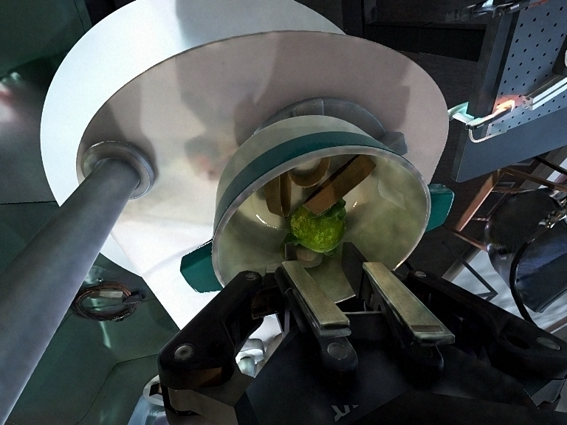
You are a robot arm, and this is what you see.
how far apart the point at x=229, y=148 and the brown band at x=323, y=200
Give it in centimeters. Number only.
7.9
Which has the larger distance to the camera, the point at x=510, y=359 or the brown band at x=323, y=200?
brown band at x=323, y=200
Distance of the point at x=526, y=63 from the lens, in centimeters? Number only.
49.6
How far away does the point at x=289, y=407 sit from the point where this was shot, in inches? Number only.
2.4
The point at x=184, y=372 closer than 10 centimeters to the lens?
yes
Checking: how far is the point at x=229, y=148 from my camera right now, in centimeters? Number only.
17.3
